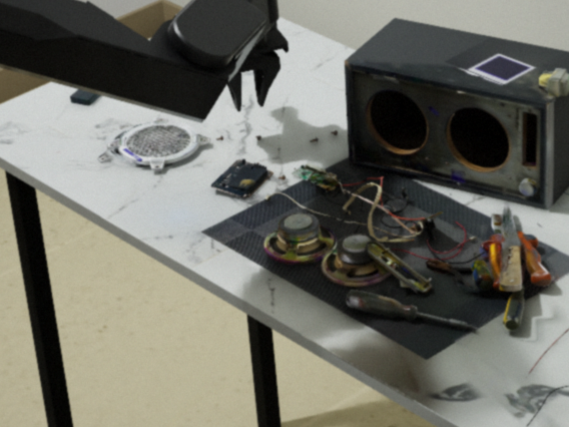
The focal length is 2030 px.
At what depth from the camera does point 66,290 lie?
3.942 metres

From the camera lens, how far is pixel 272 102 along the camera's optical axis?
9.393ft

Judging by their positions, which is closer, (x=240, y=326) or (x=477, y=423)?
(x=477, y=423)

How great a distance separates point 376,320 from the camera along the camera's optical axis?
2384 millimetres

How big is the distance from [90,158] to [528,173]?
608 mm

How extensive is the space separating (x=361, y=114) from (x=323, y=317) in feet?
1.180

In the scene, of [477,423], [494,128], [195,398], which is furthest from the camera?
[195,398]

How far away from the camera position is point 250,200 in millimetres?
2638

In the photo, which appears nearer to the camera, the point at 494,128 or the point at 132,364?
the point at 494,128

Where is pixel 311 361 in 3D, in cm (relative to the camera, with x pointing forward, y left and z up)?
(368.1, -4.8, -26.8)

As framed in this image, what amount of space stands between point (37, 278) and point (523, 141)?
0.832 m

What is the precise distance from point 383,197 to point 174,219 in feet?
0.885

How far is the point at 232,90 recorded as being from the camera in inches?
106.34

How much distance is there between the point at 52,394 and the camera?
3111mm

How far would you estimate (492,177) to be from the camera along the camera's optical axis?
8.494 feet

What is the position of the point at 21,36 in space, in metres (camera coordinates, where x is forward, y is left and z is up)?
(2.241, 0.290, 0.195)

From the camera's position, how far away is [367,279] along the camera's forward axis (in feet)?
8.029
